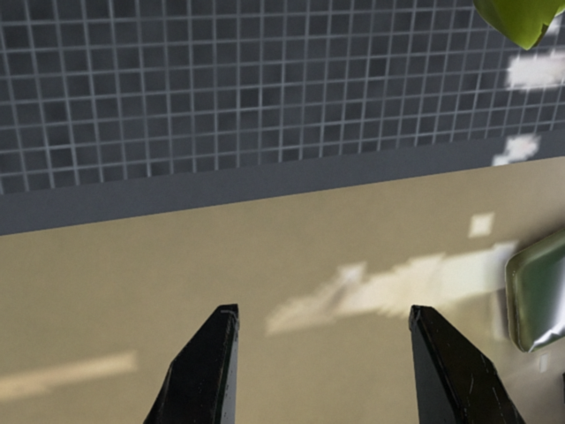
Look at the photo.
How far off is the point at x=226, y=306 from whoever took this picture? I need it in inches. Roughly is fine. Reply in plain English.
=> The camera is 5 inches from the point at x=226, y=306.
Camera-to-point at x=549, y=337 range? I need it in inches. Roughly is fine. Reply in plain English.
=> 16 inches or so.
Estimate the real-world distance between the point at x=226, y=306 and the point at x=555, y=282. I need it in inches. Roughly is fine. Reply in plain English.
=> roughly 13 inches
